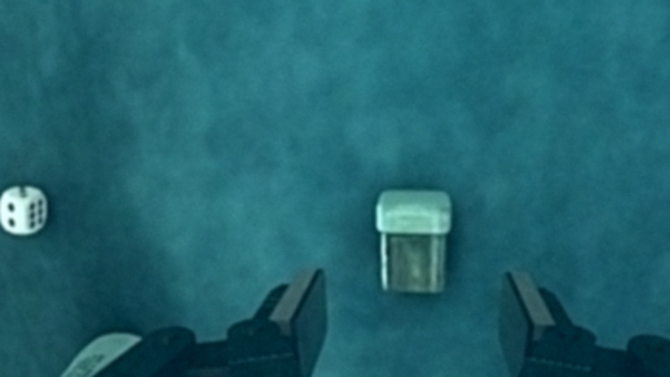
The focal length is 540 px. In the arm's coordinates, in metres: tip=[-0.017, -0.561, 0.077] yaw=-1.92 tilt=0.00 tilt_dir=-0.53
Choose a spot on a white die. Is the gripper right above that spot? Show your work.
White die: at (16, 207)
Where the gripper would land: (413, 262)
Gap right in the picture ≈ -0.174 m
Gap up in the picture ≈ 0.019 m
Picture right, in the arm's axes = (cos(yaw), sin(yaw)) = (cos(-1.92), sin(-1.92)) = (-0.342, -0.940)
Picture up, in the arm's axes = (-sin(yaw), cos(yaw)) = (0.940, -0.342)
Move = gap right × picture right + gap up × picture up = -0.174 × (-0.342, -0.940) + 0.019 × (0.940, -0.342) = (0.077, 0.157) m
Target = tip + move = (-0.017, -0.561) + (0.077, 0.157) = (0.060, -0.404) m
Length of the move = √(0.077² + 0.157²) = 0.175 m
Lined up (within 0.02 m)? 0.175 ≥ 0.02, so no
